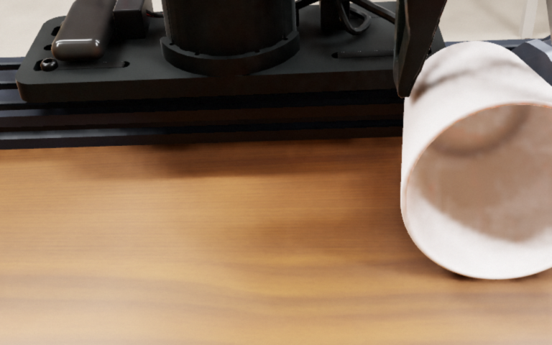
Query: For my depth test, please say which of the spot at <525, 91> and the spot at <472, 192> is the farther object. Reply in plain English.
Result: My answer is the spot at <472, 192>.
Query: Which is further into the scene, the spot at <287, 277> or the spot at <162, 38>? Reply in plain English.
Result: The farther one is the spot at <162, 38>.
Query: What's the camera depth reading for the spot at <310, 195>? Report lengths in centimetres. Reply in plain English.
Result: About 35 cm from the camera.
Query: In three-dimensional space, how far apart are the spot at <162, 38> and the spot at <287, 277>? Report lengths in centimetres. Reply in plain English.
Result: approx 13 cm
Query: What's the depth to the spot at <187, 223>? Report lengths in centimetres. Reply in plain English.
Result: Estimated at 34 cm.
